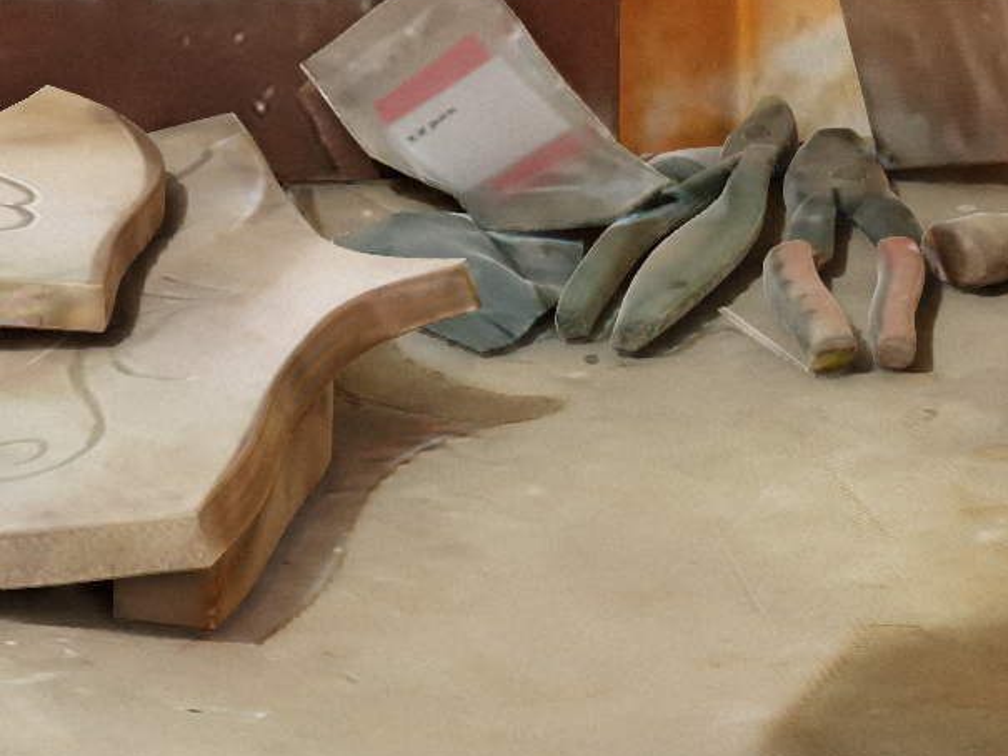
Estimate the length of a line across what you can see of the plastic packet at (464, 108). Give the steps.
Real size: about 11.0 cm
Opposite edges: (373, 8), (574, 227)
Size in the image = sqrt((574 - 373)^2 + (227 - 8)^2) = 297 px
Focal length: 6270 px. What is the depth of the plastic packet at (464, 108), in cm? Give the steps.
Depth = focal length * real size / size in the image = 6270 * 11.0 / 297 = 232.2 cm
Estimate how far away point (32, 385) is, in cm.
196.3
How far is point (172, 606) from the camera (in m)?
1.855
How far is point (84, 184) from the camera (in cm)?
207.4
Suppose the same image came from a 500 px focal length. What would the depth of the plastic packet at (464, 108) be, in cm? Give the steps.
Depth = focal length * real size / size in the image = 500 * 11.0 / 297 = 18.5 cm
